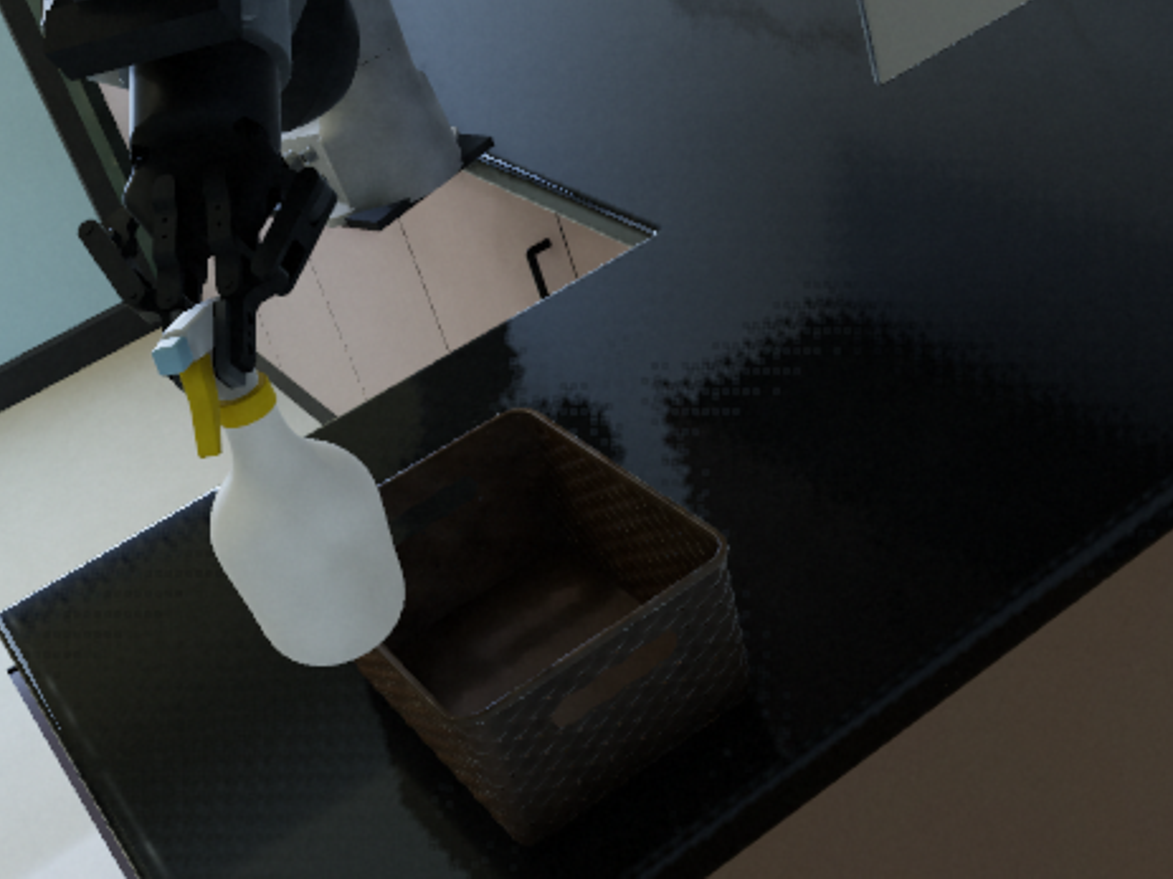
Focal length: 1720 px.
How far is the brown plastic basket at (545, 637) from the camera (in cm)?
99.2
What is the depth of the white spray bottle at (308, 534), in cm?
84.5
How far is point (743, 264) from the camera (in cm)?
138.5
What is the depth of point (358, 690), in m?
1.067
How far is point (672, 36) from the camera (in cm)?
186.2
